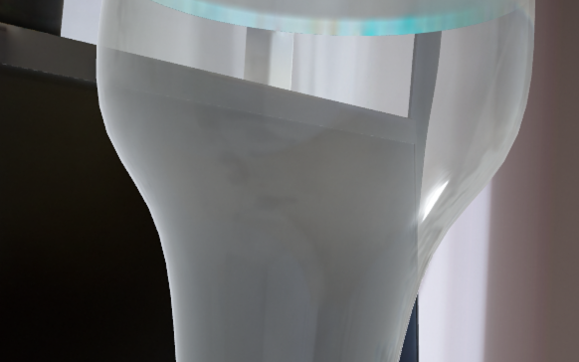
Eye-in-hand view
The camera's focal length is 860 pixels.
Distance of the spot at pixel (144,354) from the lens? 14.1 inches
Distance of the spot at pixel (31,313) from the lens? 12.5 inches
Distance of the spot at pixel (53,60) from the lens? 13.0 inches
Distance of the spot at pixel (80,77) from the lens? 13.3 inches
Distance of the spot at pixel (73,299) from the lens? 13.1 inches
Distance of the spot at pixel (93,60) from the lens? 13.5 inches
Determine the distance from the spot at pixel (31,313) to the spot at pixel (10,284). 0.6 inches
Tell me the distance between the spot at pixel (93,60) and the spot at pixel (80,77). 0.4 inches
